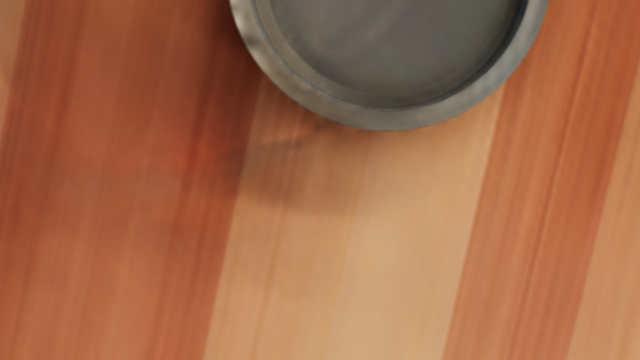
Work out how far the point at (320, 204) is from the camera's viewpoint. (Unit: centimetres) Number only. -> 21.1
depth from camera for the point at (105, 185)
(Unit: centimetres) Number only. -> 21.1
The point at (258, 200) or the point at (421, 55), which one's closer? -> point at (421, 55)
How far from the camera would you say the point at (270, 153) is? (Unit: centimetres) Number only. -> 21.0
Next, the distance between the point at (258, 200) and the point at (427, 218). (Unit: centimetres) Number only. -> 4.2
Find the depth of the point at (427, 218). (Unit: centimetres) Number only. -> 21.1
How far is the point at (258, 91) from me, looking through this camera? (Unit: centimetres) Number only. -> 20.9
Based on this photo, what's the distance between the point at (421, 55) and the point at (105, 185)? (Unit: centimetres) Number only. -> 8.4
